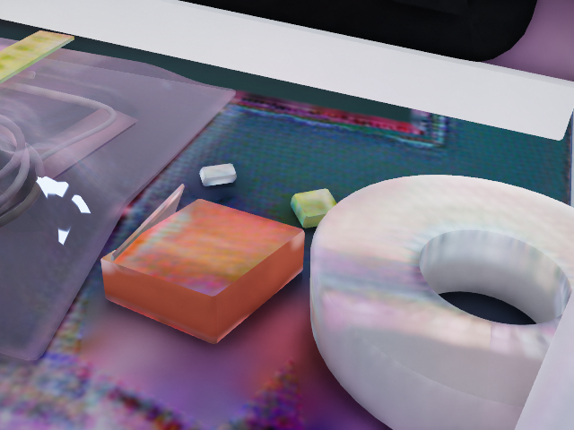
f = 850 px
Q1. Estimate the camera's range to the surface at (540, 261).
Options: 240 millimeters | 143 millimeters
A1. 240 millimeters

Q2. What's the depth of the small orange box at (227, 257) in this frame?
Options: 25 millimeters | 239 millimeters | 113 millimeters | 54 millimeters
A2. 239 millimeters

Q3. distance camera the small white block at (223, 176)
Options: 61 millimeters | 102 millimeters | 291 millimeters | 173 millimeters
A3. 291 millimeters

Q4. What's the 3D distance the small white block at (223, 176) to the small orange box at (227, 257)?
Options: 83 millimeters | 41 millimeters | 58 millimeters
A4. 58 millimeters

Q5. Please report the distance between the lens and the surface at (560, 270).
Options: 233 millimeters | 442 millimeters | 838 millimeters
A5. 233 millimeters

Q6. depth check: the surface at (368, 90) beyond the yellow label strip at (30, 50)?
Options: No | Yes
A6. No

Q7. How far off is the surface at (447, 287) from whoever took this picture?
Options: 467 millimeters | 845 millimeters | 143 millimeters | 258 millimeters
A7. 258 millimeters

